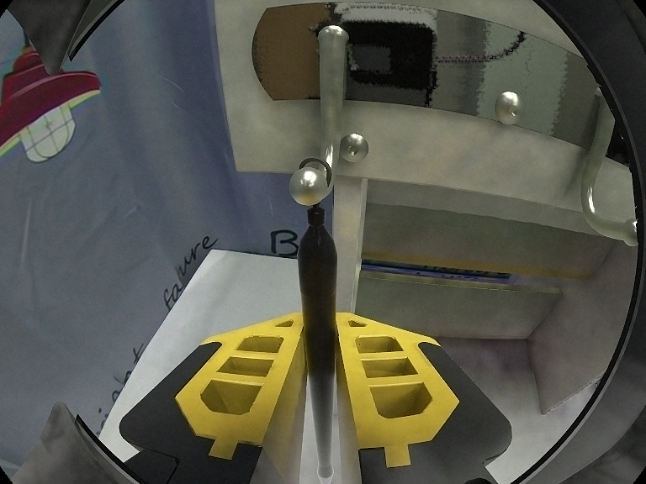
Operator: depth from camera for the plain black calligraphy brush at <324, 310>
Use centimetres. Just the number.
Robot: 6.8
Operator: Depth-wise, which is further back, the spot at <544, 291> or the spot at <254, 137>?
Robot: spot at <544, 291>
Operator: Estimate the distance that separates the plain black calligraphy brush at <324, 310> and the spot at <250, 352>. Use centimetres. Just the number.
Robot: 2.2
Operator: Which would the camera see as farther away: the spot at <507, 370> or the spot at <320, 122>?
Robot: spot at <507, 370>
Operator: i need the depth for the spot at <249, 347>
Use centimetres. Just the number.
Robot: 7.1
